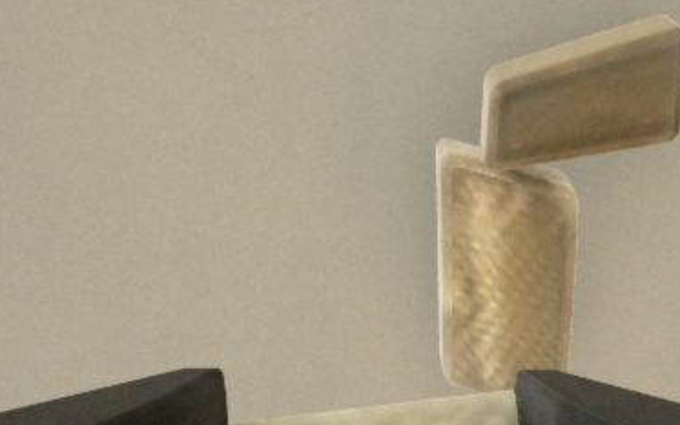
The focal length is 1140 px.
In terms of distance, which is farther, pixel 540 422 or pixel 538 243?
pixel 538 243

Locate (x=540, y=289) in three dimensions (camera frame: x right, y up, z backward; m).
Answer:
(0.021, -0.008, -0.120)

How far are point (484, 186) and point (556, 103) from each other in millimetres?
12

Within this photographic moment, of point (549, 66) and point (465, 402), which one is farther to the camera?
point (549, 66)

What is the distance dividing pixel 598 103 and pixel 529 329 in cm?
2.6

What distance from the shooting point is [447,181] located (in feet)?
0.38

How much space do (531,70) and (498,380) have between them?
35mm

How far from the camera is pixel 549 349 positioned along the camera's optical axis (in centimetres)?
12.2

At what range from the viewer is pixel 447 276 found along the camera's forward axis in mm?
120

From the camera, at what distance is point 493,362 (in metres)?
0.12

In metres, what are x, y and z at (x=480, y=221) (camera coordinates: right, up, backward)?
(0.015, -0.001, -0.118)

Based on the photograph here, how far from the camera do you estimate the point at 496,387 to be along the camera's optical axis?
0.12 meters

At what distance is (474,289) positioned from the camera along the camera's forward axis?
12.0 centimetres

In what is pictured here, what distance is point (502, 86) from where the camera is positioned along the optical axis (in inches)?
4.35

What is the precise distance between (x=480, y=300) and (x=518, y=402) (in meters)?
0.05

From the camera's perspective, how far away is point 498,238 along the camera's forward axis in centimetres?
11.8

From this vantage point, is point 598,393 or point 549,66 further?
point 549,66

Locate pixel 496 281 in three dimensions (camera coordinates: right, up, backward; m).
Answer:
(0.017, -0.007, -0.120)

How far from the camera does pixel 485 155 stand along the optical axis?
0.373 ft
